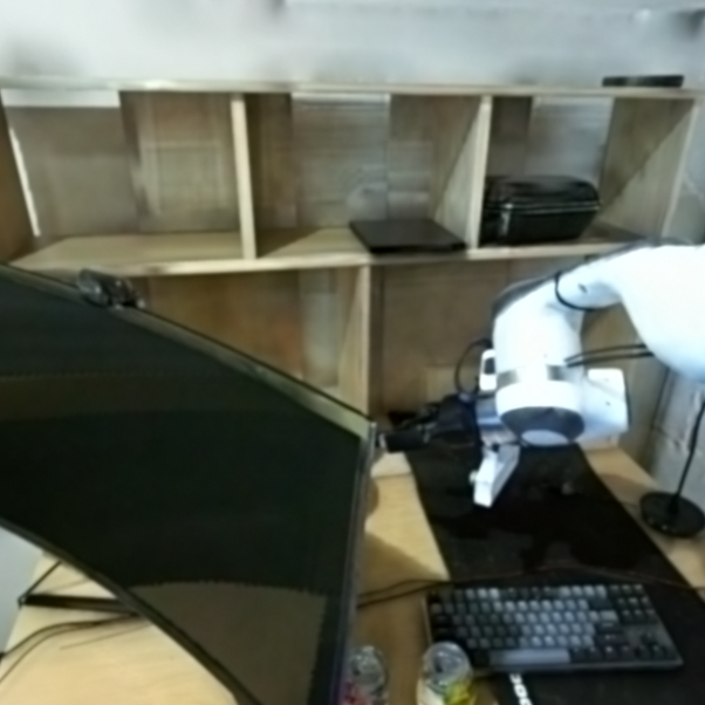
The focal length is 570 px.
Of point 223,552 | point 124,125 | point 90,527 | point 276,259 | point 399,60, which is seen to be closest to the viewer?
point 223,552

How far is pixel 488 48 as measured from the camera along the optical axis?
115.7 cm

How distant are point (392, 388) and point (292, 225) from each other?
46.6cm

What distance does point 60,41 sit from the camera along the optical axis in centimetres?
102.2

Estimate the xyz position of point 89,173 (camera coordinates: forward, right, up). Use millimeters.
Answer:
(1116, -506, 343)

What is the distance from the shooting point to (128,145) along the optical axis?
1.064 meters

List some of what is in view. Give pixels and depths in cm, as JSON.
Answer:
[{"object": "black gooseneck lamp", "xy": [691, 522], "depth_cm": 105.4}, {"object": "black case", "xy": [540, 200], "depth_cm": 101.6}, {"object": "yellow can", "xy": [452, 675], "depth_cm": 68.1}, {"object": "black curved monitor", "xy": [36, 392], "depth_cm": 73.9}]

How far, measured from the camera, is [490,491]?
72.2 centimetres

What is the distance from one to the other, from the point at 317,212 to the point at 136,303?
2.213ft

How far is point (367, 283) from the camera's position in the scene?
101.6cm

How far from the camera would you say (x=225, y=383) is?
0.531 meters

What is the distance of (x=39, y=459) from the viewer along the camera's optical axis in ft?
2.563

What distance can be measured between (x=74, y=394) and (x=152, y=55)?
691mm

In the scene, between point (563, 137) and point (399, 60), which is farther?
point (563, 137)

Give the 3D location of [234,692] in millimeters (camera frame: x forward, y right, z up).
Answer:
(647, -135, -391)

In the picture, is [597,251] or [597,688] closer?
[597,688]

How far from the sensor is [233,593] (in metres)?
0.604

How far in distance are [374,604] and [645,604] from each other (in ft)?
1.390
